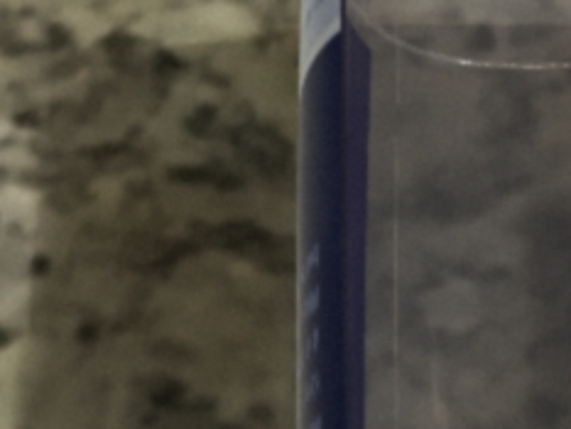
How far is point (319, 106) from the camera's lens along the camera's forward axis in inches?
6.00

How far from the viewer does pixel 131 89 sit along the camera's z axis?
226 millimetres

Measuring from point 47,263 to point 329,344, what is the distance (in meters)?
0.08

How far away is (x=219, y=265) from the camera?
0.21 meters

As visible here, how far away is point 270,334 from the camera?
208 millimetres

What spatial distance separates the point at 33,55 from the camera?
228mm

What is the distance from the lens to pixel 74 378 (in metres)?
0.20

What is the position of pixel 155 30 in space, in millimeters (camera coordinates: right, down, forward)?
(-16, -23, 230)

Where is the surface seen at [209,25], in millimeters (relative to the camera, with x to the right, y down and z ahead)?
(-9, -23, 231)

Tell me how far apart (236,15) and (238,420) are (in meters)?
0.06

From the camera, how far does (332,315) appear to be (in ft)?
0.46

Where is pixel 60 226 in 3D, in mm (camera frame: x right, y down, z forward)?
(-26, 1, 216)

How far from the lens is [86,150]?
0.725 ft

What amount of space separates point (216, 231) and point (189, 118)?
16mm

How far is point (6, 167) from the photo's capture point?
0.22 metres
